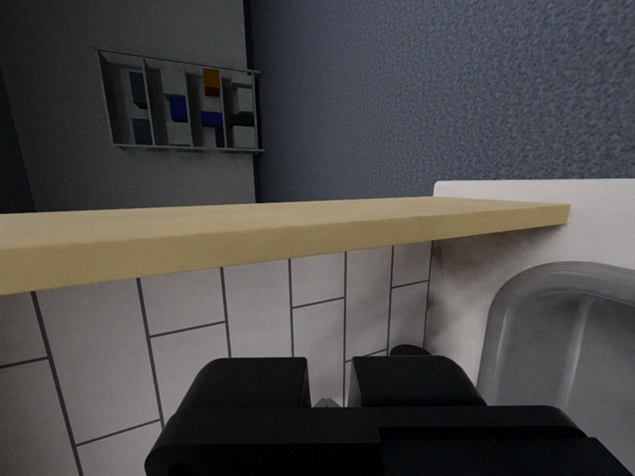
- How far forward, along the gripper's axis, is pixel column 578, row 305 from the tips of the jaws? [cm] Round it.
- 4cm
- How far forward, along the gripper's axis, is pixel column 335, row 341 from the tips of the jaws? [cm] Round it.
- 4cm
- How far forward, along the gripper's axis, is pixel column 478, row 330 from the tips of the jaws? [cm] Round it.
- 3cm
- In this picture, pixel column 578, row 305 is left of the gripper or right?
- Right
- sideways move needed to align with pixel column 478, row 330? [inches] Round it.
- Right 4in
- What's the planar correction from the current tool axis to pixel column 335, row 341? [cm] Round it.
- Right 1cm, then up 1cm
